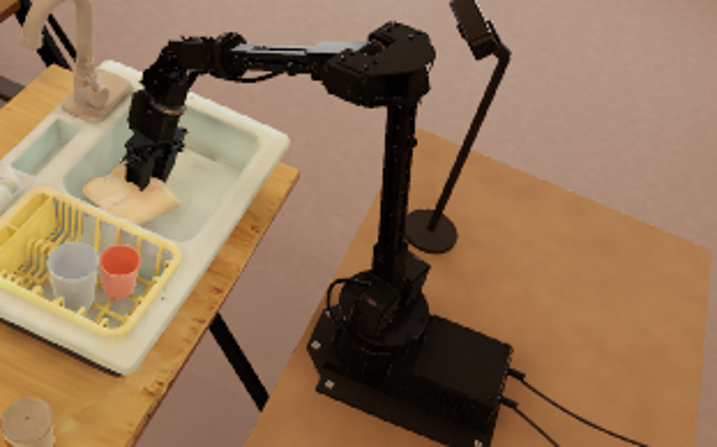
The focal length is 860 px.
- Of the red cup located at (114, 268) and the container located at (35, 434), which is a longer way from the camera? Tell me briefly.
- My answer is the red cup.
- what is distance of the light blue cup located at (68, 270) to the camera
Tell me briefly.
- Roughly 88.3 centimeters from the viewpoint.
- please estimate depth for the surface at (524, 392)
Tell me briefly.
- Maybe 102.5 centimeters.
- Which has the lower depth value, the surface at (118, 293) or the surface at (667, 360)? Tell me briefly.
- That's the surface at (118, 293).
- Q: distance between the light blue cup located at (68, 270) and the container located at (35, 434)? Tell me briefly.
- About 18.2 centimeters.
